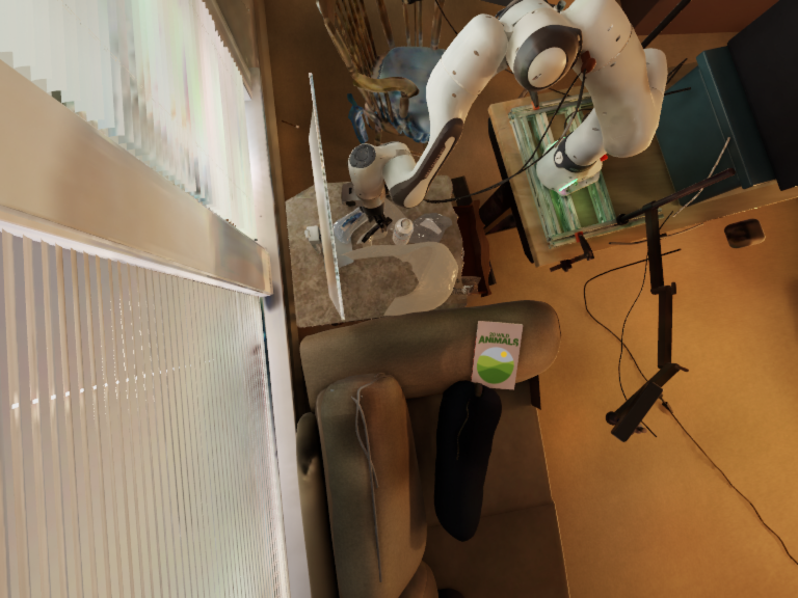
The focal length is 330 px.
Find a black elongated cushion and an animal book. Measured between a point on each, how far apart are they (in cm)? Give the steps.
Black elongated cushion: pixel (468, 455), depth ≈ 101.9 cm
Animal book: pixel (501, 346), depth ≈ 109.9 cm
Offset across the image ≈ 35.5 cm
Depth offset = 109.9 - 101.9 = 8.0 cm
Total distance = sqrt(offset across the image^2 + depth offset^2) = sqrt(35.5^2 + 8.0^2) = 36.4 cm
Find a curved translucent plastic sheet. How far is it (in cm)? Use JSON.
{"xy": [431, 291], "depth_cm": 117.7}
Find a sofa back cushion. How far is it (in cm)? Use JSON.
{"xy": [358, 472], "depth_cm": 87.8}
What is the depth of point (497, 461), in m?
1.321
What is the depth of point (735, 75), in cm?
97.8
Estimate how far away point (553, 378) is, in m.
1.829
